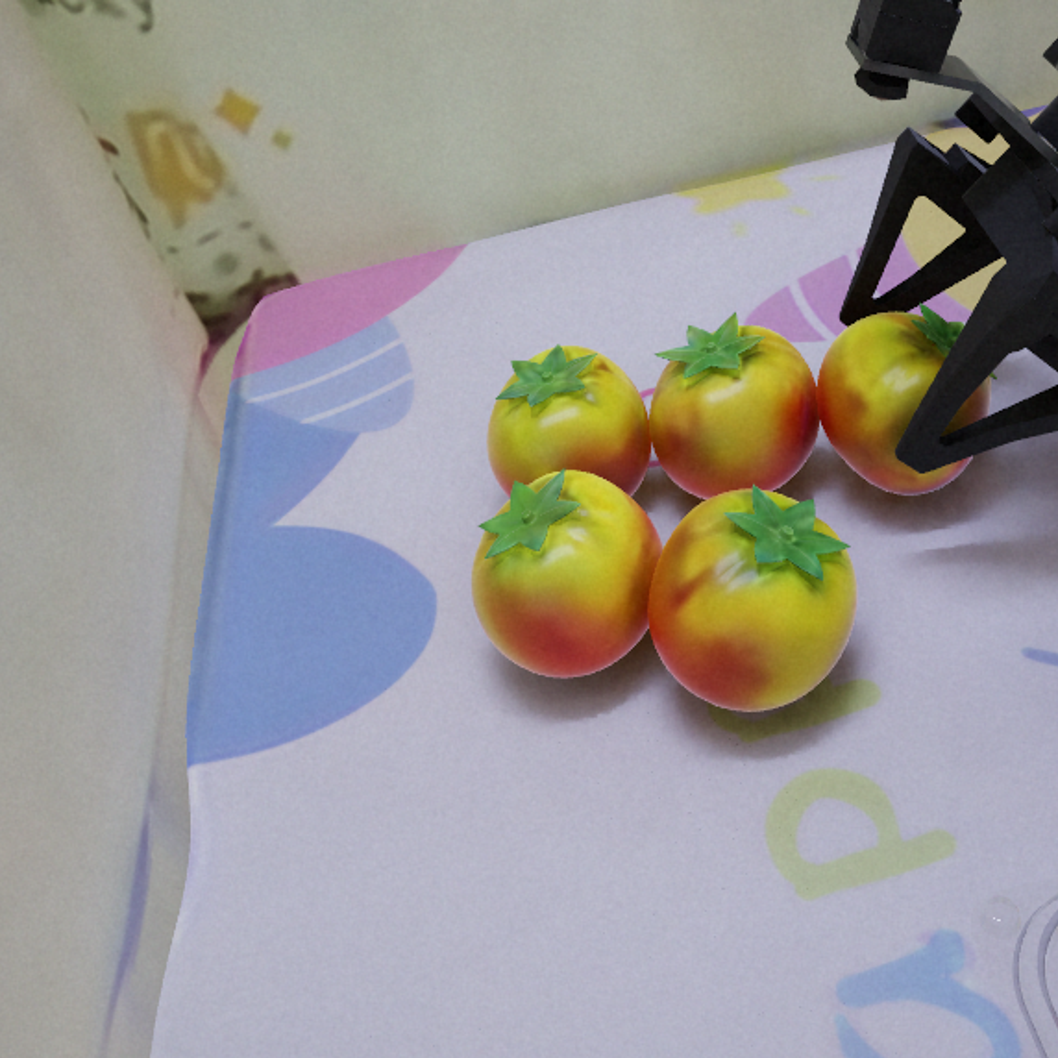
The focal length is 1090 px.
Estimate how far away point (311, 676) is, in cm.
41.8
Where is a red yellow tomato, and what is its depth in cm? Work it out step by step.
Pixel: (779, 627)
Edge pixels: (726, 708), (780, 494)
Size in the image = √((780 - 726)² + (708 - 494)²) = 221 px
True size ≈ 7.3 cm
Distance from the camera = focal length × true size / size in the image = 1090 × 7.3 / 221 = 36.0 cm
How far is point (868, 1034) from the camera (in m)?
0.29
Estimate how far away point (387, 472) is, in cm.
51.0
